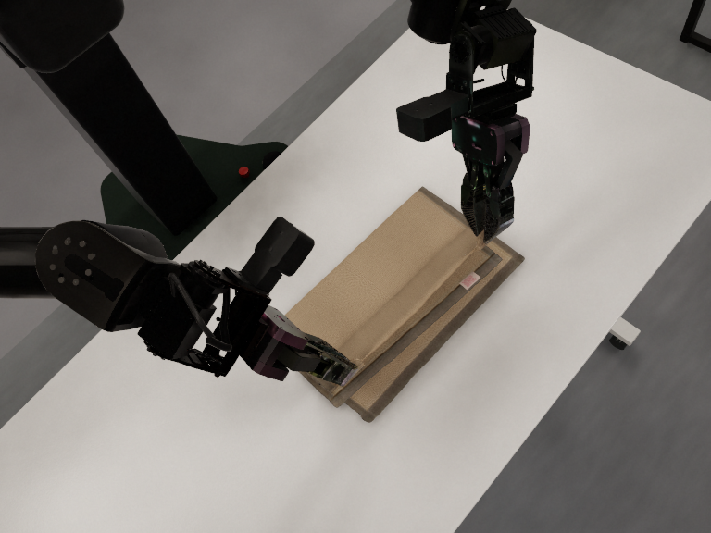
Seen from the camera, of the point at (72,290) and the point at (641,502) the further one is the point at (641,502).
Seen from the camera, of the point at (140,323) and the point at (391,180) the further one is the point at (391,180).
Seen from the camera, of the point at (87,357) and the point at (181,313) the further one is the point at (87,357).
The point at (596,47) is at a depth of 83.4 inches.
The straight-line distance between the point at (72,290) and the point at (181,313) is 3.9 inches.
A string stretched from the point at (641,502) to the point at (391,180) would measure 39.8 inches.
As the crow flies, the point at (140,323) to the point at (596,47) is 76.1 inches.
